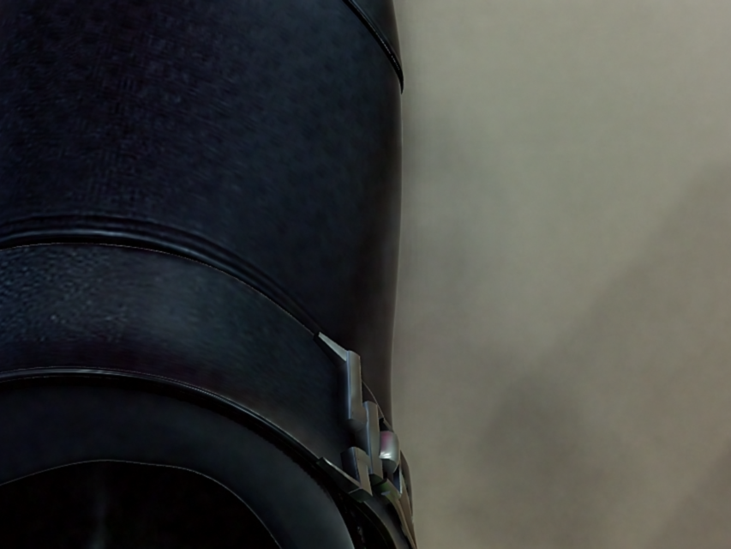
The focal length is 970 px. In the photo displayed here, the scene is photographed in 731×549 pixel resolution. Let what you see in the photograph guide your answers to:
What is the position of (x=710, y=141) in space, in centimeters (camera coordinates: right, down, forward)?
(8.4, -3.3, 23.9)

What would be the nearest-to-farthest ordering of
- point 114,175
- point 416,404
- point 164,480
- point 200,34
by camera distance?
point 114,175 < point 200,34 < point 164,480 < point 416,404

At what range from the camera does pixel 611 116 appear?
23.5cm

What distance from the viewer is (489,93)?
0.230 meters

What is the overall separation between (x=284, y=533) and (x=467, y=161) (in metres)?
0.128

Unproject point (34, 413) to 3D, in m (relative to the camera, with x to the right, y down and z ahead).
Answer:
(-0.040, 0.017, 0.115)

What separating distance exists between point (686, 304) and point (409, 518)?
109mm

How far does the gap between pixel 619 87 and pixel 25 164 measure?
0.487 ft

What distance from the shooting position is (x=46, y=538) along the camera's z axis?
0.571 ft

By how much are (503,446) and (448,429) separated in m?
0.014

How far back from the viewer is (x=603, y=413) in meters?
0.233

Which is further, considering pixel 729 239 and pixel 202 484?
pixel 729 239

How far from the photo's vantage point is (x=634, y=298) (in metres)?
0.235

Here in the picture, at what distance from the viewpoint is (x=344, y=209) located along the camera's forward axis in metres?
0.172

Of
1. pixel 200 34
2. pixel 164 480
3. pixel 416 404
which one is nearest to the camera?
pixel 200 34

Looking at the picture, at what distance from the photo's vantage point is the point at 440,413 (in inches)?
8.90

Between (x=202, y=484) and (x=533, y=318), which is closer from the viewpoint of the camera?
(x=202, y=484)

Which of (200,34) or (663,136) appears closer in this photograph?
(200,34)

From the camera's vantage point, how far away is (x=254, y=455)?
0.403 ft

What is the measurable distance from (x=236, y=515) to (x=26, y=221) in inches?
3.23

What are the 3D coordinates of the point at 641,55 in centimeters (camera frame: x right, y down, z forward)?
(6.7, -5.3, 23.6)

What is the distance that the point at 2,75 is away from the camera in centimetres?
15.2
